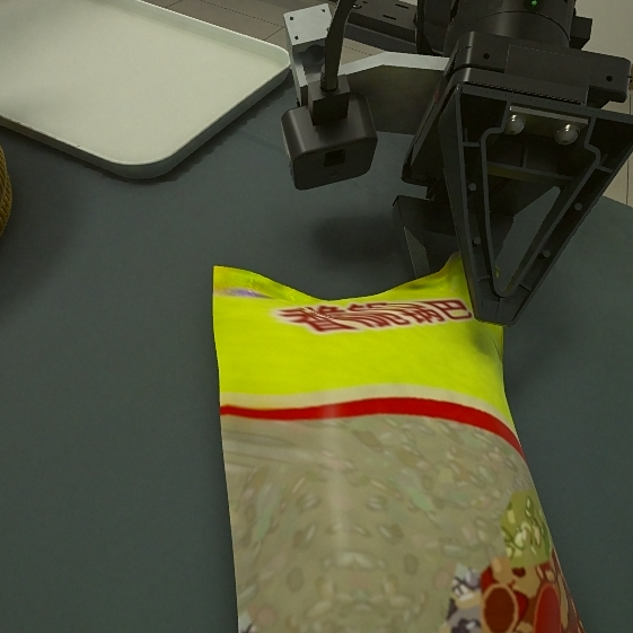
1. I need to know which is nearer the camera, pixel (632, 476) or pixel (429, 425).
Pixel (429, 425)
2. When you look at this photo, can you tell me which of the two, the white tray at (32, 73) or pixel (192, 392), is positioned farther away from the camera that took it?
The white tray at (32, 73)
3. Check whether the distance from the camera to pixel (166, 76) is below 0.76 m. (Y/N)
Y
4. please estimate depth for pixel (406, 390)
0.153 m
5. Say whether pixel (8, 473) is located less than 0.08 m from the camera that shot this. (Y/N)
N
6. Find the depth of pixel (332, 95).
0.177 m
